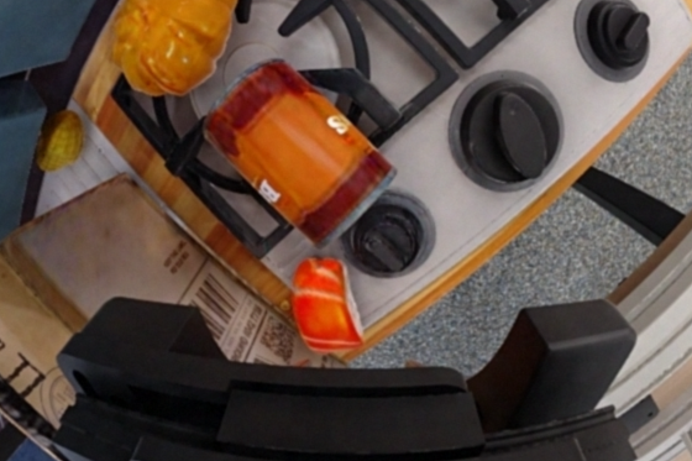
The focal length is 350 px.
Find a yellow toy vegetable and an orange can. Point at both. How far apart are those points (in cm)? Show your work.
Yellow toy vegetable: at (59, 131), depth ≈ 16.9 cm
Orange can: at (340, 188), depth ≈ 11.4 cm
Difference across the image ≈ 19.4 cm
Depth difference = 16.9 - 11.4 = 5.5 cm
Straight-line distance = sqrt(difference across the image^2 + depth difference^2) = sqrt(19.4^2 + 5.5^2) = 20.2 cm
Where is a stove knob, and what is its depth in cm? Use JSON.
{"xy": [519, 151], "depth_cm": 13.8}
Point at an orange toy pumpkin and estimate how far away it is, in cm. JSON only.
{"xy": [182, 48], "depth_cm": 11.2}
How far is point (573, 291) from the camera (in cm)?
77.3
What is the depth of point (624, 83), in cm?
13.9
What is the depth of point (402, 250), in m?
0.167
